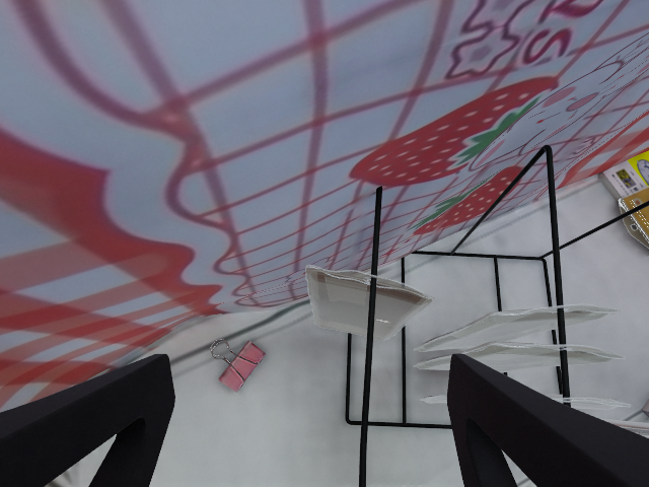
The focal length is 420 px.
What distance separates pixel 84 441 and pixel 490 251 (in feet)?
1.811

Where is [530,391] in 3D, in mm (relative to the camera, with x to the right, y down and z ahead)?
(34, 24, 68)

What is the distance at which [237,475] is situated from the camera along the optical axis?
46.4cm

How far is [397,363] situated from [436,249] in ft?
0.522

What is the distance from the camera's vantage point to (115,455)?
85 millimetres

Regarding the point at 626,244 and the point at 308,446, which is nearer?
the point at 308,446

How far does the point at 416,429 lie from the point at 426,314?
0.136 m

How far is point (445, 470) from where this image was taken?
46.7cm

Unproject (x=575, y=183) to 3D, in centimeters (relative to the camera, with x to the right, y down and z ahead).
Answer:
(36.0, -8.6, 58.9)

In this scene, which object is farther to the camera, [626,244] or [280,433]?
[626,244]

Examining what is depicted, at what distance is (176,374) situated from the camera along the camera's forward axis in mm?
499

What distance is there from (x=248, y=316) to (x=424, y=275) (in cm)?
22.9

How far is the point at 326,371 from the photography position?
50.2cm

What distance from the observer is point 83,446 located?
6.8 cm

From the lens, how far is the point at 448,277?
1.778 feet

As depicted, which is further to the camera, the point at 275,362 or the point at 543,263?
the point at 543,263

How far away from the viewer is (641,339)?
1.693 feet

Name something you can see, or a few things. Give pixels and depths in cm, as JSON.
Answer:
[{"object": "pink binder clip", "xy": [241, 364], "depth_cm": 49.2}, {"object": "flat rectangular packet", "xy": [331, 287], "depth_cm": 28.7}]
